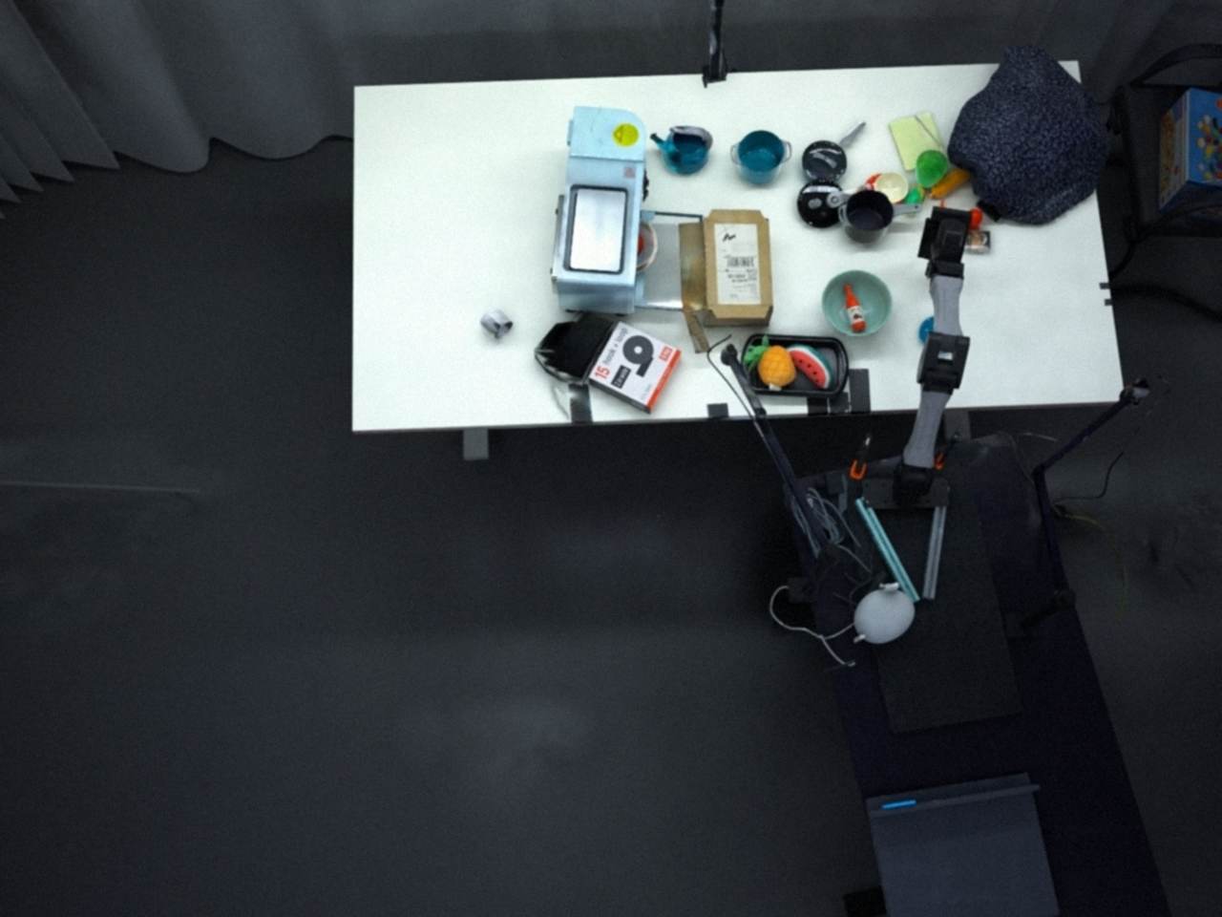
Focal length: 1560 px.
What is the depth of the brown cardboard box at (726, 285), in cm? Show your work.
Actual span ≈ 28.0 cm
Endpoints: (723, 209), (728, 327)
Apparent span = sqrt((728 - 723)^2 + (327 - 209)^2) = 118 px
Depth = focal length * actual span / apparent span = 1560 * 28.0 / 118 = 370.2 cm
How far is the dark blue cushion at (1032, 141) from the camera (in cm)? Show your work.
Actual span ≈ 38.0 cm
Endpoints: (976, 93), (1092, 193)
Apparent span = sqrt((1092 - 976)^2 + (193 - 93)^2) = 153 px
Depth = focal length * actual span / apparent span = 1560 * 38.0 / 153 = 387.5 cm
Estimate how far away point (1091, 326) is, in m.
3.763
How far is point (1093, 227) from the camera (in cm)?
383.4
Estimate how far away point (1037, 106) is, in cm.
374.6
